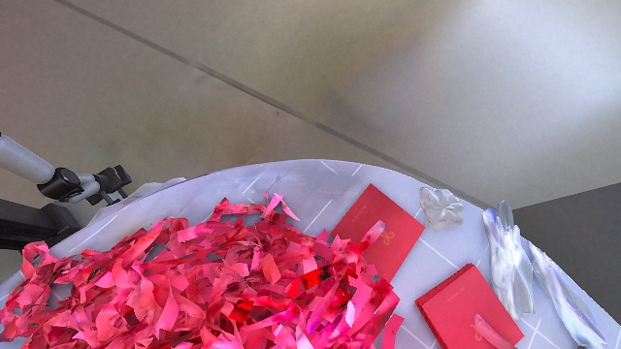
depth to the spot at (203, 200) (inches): 20.8
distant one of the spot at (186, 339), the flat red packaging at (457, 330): flat red packaging at (457, 330)
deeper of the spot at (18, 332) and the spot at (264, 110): spot at (264, 110)
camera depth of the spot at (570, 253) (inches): 40.2
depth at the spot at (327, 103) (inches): 63.9
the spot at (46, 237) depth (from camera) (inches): 37.4
